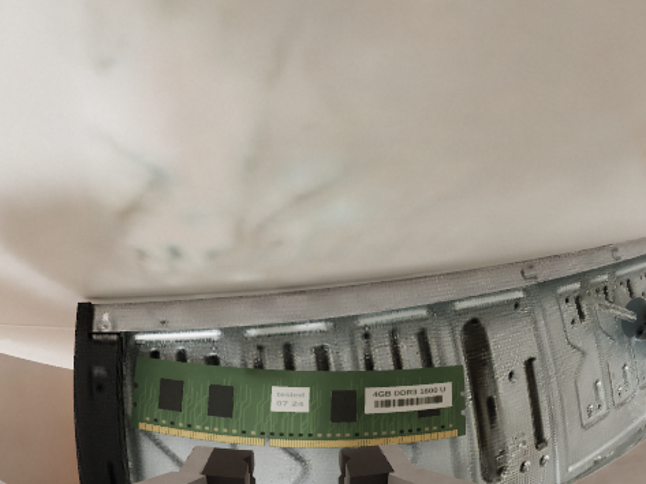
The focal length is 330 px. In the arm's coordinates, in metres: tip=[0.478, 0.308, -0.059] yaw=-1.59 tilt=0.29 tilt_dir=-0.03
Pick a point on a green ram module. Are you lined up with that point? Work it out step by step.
Green ram module: at (232, 394)
Where the gripper would land: (295, 446)
Gap right in the image ≈ -0.023 m
Gap up in the image ≈ 0.021 m
Image right, in the arm's axes = (cos(yaw), sin(yaw)) = (cos(-1.59), sin(-1.59)) = (-0.019, -1.000)
Image up, in the arm's axes = (-sin(yaw), cos(yaw)) = (1.000, -0.019)
Move = gap right × image right + gap up × image up = -0.023 × (-0.019, -1.000) + 0.021 × (1.000, -0.019) = (0.021, 0.023) m
Goal = tip + move = (0.478, 0.308) + (0.021, 0.023) = (0.499, 0.331) m
Distance to move = √(0.021² + 0.023²) = 0.031 m
Lined up (within 0.02 m)? 0.031 ≥ 0.02, so no
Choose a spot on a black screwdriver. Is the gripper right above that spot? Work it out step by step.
Black screwdriver: at (645, 311)
Where the gripper would land: (295, 446)
Gap right in the image ≈ 0.187 m
Gap up in the image ≈ 0.033 m
Image right, in the arm's axes = (cos(yaw), sin(yaw)) = (cos(-1.59), sin(-1.59)) = (-0.019, -1.000)
Image up, in the arm's axes = (-sin(yaw), cos(yaw)) = (1.000, -0.019)
Move = gap right × image right + gap up × image up = 0.187 × (-0.019, -1.000) + 0.033 × (1.000, -0.019) = (0.029, -0.188) m
Goal = tip + move = (0.478, 0.308) + (0.029, -0.188) = (0.507, 0.120) m
Distance to move = √(0.029² + (-0.188)²) = 0.190 m
Lined up (within 0.02 m)? 0.190 ≥ 0.02, so no
